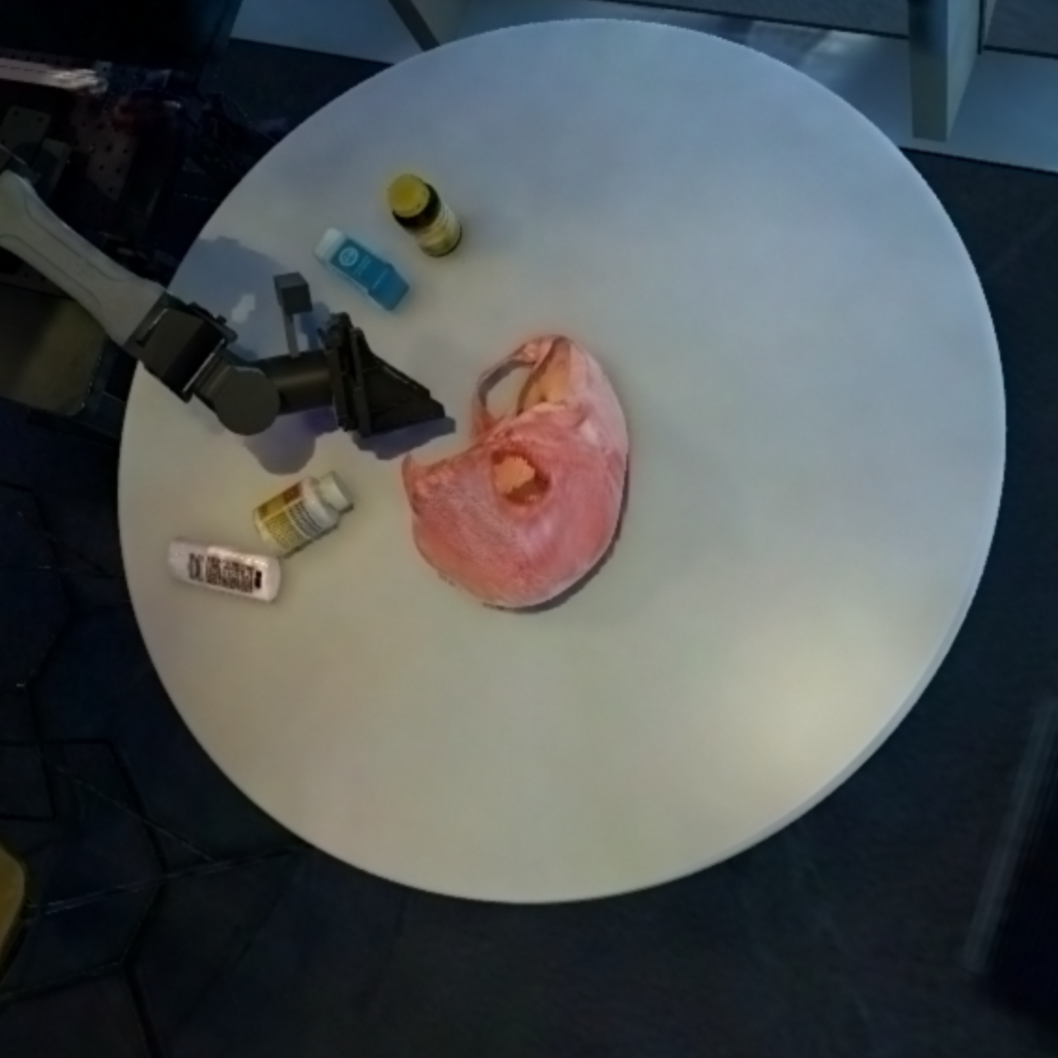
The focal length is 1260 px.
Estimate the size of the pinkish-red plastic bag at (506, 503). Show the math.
Actual span: about 23.5 cm
Endpoints: (443, 573), (612, 386)
Apparent span = sqrt((612 - 443)^2 + (573 - 386)^2) = 252 px
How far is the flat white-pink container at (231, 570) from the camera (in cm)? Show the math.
Actual span: about 7.9 cm
Endpoints: (205, 564), (279, 581)
Apparent span = sqrt((279 - 205)^2 + (581 - 564)^2) = 76 px
Depth = focal length * actual span / apparent span = 1260 * 7.9 / 76 = 131.0 cm
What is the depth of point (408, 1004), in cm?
220.7
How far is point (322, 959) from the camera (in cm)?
228.4
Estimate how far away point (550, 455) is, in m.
1.065
